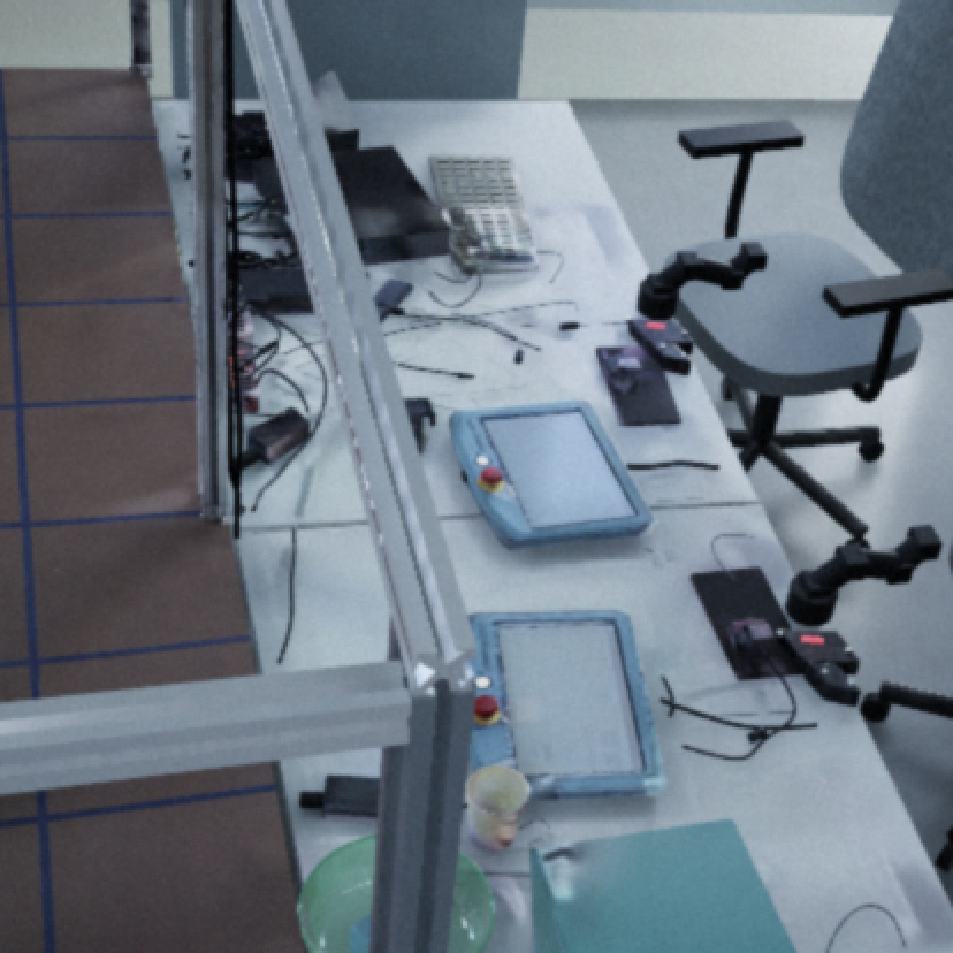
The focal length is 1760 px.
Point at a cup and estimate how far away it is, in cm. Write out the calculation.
Position in the image: (496, 813)
Edges: (497, 767), (497, 851)
Span in the image = 851 − 767 = 84 px
Actual span ≈ 9.6 cm
Distance = focal length × actual span ÷ span in the image = 1760 × 9.6 ÷ 84 = 201.1 cm
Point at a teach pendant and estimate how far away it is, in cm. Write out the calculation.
Position in the image: (578, 493)
Edges: (465, 483), (625, 463)
Span in the image = √((625 − 465)² + (483 − 463)²) = 161 px
Actual span ≈ 24.1 cm
Distance = focal length × actual span ÷ span in the image = 1760 × 24.1 ÷ 161 = 263.5 cm
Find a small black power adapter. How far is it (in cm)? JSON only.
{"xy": [348, 802], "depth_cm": 202.1}
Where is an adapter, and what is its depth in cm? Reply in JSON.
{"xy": [293, 427], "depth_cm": 250.7}
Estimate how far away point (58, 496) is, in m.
2.24
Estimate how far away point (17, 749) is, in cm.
78.0
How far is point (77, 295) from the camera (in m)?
2.57
